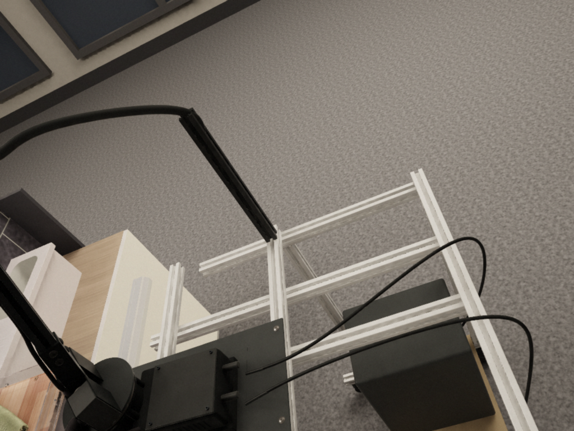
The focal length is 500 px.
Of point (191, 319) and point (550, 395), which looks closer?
point (550, 395)

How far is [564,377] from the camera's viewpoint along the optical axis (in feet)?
3.456

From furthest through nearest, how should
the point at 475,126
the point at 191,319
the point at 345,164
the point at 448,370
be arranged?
the point at 345,164, the point at 475,126, the point at 191,319, the point at 448,370

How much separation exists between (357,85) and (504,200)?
0.979 m

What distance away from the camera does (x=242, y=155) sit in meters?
2.206

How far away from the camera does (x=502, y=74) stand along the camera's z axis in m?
1.808

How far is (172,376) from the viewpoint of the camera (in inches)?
25.08

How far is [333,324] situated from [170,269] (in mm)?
645

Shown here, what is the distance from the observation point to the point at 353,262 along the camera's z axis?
1.516 m

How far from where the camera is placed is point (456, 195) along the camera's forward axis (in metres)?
1.521

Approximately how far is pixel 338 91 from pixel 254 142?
0.439 m

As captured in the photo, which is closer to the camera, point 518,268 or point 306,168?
point 518,268

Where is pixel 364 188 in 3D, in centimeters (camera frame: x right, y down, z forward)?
(26.8, -9.4, 171.9)

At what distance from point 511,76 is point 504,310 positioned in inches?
38.14

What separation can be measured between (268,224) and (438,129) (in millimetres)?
1154

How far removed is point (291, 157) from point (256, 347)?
1.415 m

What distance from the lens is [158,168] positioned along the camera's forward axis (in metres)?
2.470

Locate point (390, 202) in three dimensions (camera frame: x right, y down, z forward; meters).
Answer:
(0.169, -0.021, 0.813)

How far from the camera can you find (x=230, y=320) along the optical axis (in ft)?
2.594

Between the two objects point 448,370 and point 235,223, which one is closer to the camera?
point 448,370

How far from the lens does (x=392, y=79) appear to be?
2099 millimetres

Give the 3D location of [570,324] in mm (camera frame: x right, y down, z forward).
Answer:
(639, 245, 1120)

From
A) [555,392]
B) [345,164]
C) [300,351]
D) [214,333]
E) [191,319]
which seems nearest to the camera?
[300,351]
